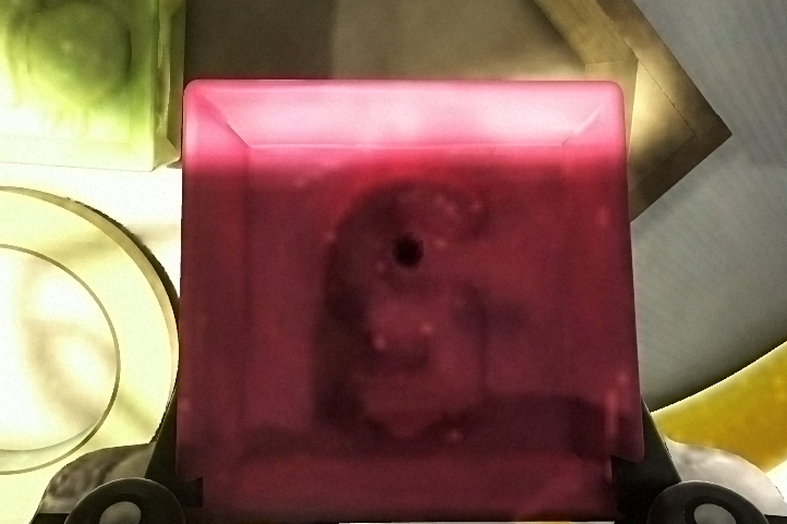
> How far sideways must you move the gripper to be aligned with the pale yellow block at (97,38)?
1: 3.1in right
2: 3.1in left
2: 3.1in left
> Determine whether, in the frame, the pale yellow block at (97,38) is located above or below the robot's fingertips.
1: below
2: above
2: above
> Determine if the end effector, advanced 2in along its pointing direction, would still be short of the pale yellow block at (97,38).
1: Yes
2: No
1: Yes
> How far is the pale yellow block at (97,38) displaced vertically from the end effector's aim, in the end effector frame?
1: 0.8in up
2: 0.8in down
1: 0.8in up
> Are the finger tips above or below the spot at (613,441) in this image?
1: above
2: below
1: above
